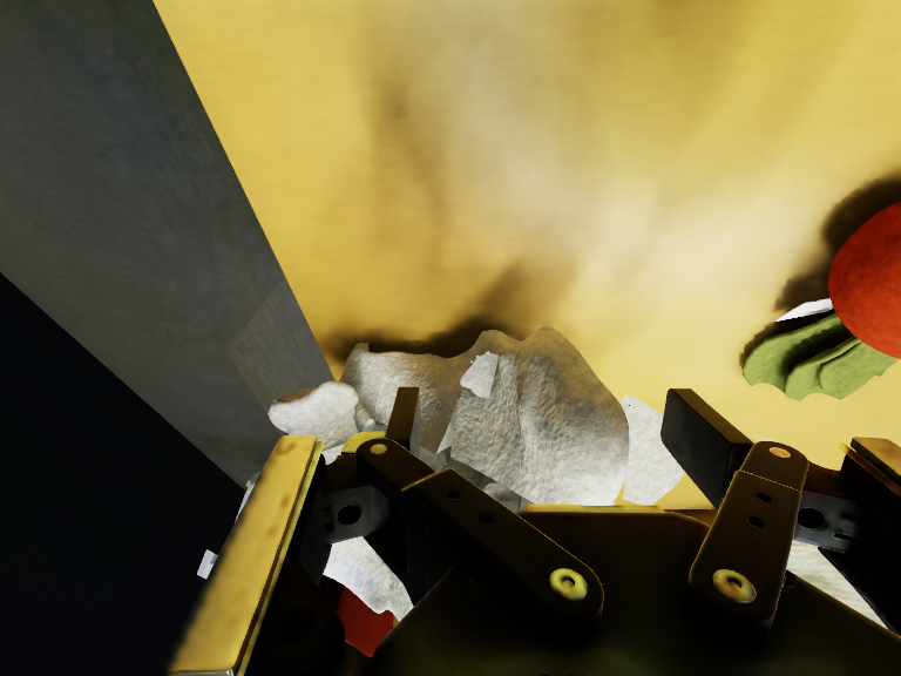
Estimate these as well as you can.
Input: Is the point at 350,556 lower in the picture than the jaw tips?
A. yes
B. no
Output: A
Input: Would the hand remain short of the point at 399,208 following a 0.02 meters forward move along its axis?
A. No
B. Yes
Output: B
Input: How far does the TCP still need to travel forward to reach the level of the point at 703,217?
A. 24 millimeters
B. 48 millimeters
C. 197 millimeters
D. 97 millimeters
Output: B
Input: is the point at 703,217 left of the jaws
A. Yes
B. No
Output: B
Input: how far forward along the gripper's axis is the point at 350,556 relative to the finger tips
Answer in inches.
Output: 0.4 inches
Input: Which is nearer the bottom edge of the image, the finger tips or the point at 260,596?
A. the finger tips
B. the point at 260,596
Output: B
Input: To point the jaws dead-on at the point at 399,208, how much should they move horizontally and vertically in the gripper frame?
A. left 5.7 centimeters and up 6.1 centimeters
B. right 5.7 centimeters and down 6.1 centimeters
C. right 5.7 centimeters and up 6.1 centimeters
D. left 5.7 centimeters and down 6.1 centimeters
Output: A
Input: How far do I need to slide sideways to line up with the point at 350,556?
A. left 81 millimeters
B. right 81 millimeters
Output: A
